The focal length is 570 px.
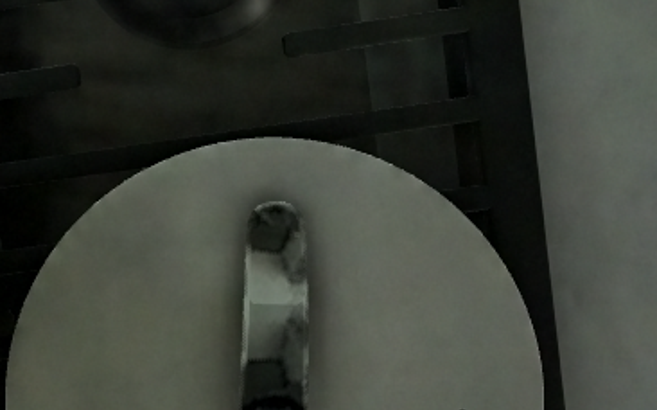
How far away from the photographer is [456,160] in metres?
0.271

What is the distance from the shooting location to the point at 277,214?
0.662 ft

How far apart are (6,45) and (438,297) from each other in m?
0.236

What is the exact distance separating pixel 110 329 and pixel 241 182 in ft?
0.239

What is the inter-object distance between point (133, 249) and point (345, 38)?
0.372 feet

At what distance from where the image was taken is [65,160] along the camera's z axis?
21.3 centimetres

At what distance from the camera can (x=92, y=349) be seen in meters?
0.206

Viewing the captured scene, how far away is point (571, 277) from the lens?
29.4cm

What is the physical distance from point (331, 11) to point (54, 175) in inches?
6.04

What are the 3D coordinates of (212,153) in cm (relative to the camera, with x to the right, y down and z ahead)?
(-4.3, -1.9, 20.1)

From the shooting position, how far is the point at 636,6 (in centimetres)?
27.7

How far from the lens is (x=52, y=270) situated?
0.200m

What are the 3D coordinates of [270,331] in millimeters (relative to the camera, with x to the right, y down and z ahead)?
(-21, 41, 192)

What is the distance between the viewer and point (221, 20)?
0.267 m

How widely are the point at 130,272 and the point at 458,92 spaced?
0.165 m

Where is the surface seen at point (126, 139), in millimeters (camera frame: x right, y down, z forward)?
(-104, -34, 277)

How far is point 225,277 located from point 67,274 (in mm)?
58

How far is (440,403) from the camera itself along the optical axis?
0.734 ft
